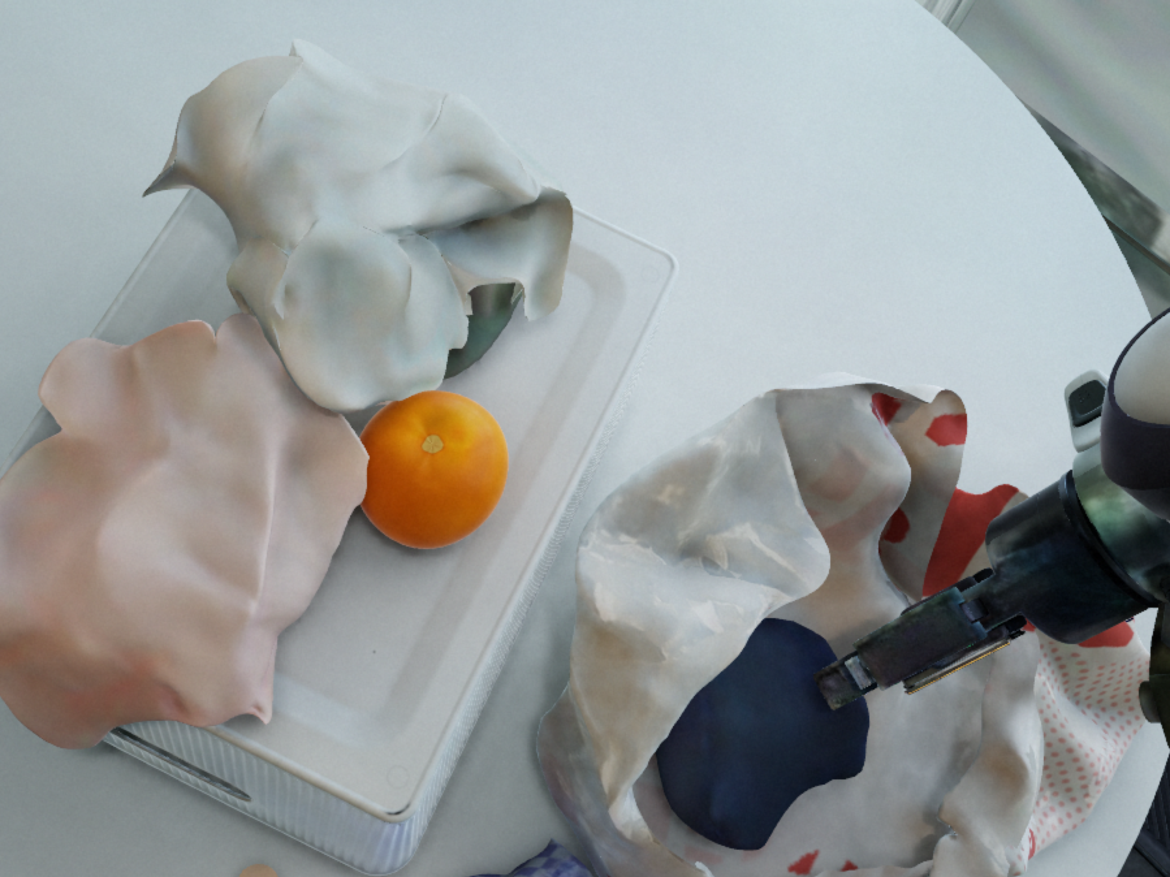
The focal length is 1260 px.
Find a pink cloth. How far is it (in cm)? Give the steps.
Position in the image: (240, 528)
Edges: (70, 749), (251, 316)
Span in the image = sqrt((251 - 70)^2 + (749 - 316)^2) = 469 px
Actual span ≈ 23.7 cm
Depth = focal length * actual span / span in the image = 1260 * 23.7 / 469 = 63.7 cm
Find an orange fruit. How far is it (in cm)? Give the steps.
Position in the image: (444, 456)
Edges: (434, 390), (434, 548)
Span in the image = 548 - 390 = 158 px
Actual span ≈ 7.8 cm
Depth = focal length * actual span / span in the image = 1260 * 7.8 / 158 = 62.2 cm
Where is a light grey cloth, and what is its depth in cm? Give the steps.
Position in the image: (368, 206)
Edges: (246, 60), (468, 334)
Span in the image = sqrt((468 - 246)^2 + (334 - 60)^2) = 353 px
Actual span ≈ 17.4 cm
Depth = focal length * actual span / span in the image = 1260 * 17.4 / 353 = 62.1 cm
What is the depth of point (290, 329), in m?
0.589
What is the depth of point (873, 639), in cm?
63.8
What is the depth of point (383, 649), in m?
0.621
